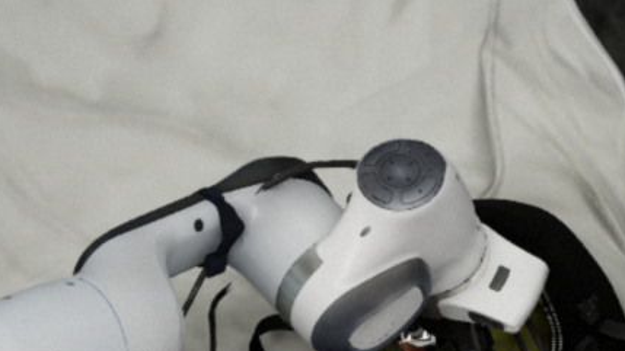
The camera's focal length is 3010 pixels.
How far off is the spot at pixel [440, 51] from whoever took this picture (m)?
roughly 2.86 m
How far off is the spot at pixel [242, 142] from whoever took this picture (m)?
roughly 2.84 m
How far off is the spot at pixel [226, 278] from whoever took this picture (m)?
roughly 2.81 m
How far off is the spot at pixel [542, 257] from whoever took this picture (m)?
roughly 2.64 m
How far off is the spot at pixel [410, 310] from whoever took this picture (m)?
roughly 2.38 m
How far off is the spot at pixel [16, 337] from whoever took this picture (m)?
roughly 2.13 m
depth from camera for the spot at pixel [327, 319]
Use m.
roughly 2.34 m
